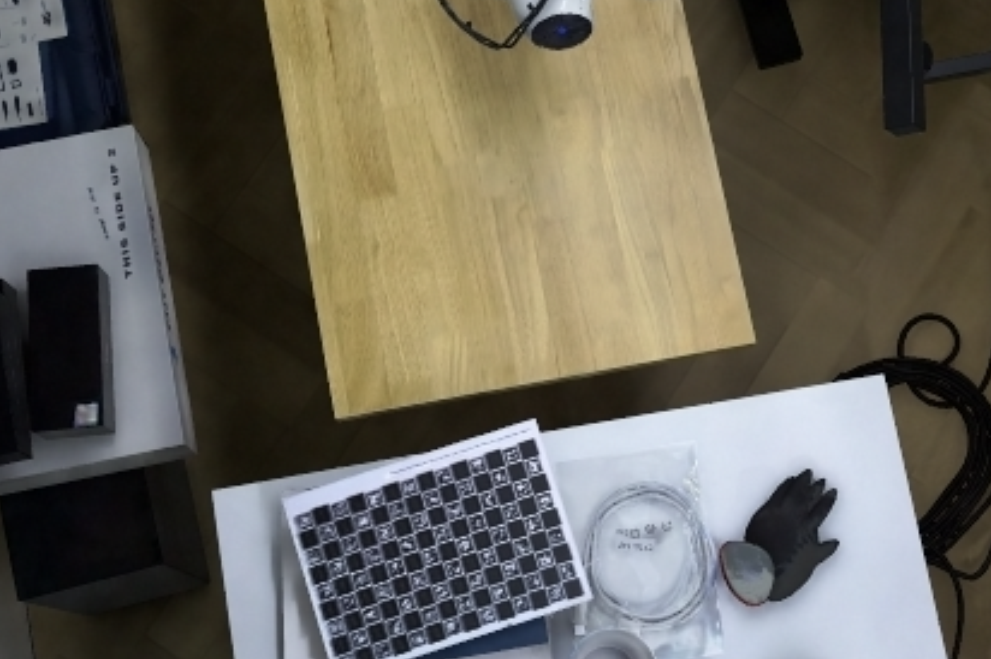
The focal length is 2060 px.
Measured along its longest side, the calibration board seen at 436,573 is about 0.30 m.
Of the black box seen at 111,544 and the calibration board seen at 436,573, the camera is closer to the calibration board.
The real width of the calibration board seen at 436,573 is about 0.21 m.
